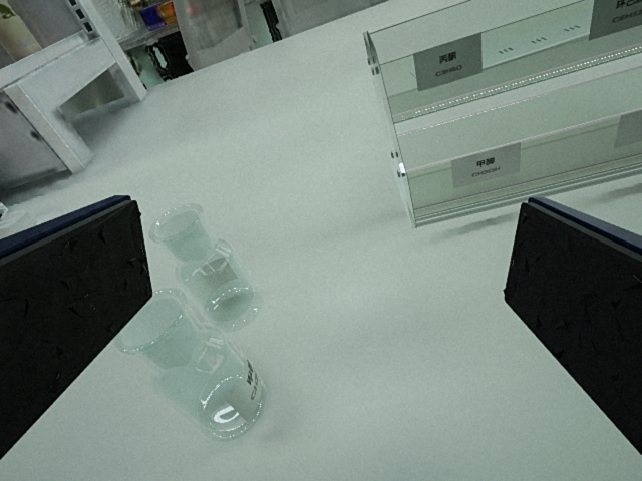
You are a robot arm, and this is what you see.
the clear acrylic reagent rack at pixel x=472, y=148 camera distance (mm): 314
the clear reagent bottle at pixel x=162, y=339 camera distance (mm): 159
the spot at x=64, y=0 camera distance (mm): 780
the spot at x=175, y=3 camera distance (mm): 1154
